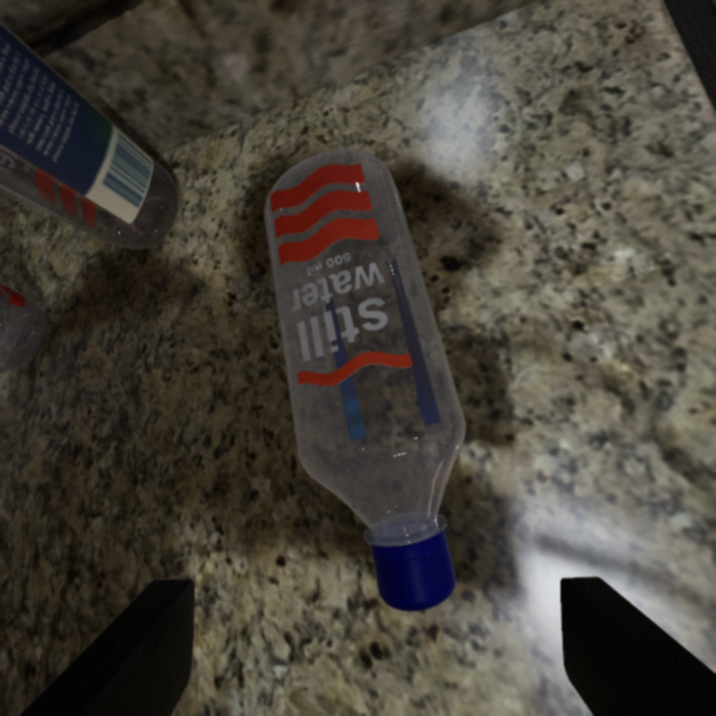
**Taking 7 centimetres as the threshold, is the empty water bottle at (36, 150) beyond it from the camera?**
Yes

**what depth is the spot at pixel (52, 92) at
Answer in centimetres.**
14.9 centimetres

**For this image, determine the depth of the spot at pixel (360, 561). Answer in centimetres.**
14.6 centimetres

